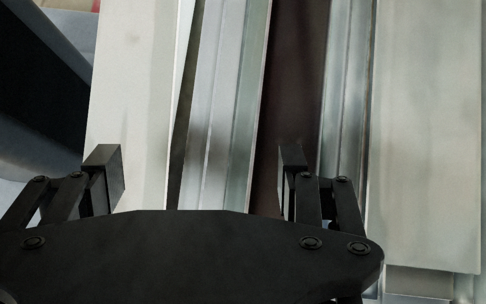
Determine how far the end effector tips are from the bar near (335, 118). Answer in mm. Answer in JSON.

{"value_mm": 87}

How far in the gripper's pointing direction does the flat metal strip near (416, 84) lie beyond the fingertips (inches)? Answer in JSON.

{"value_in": 2.1}

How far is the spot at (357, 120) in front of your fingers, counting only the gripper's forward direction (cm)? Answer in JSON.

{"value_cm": 6.1}

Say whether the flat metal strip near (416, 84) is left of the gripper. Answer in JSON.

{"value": false}

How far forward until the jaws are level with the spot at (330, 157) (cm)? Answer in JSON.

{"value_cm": 5.2}

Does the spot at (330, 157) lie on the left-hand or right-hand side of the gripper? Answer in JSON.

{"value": "right"}

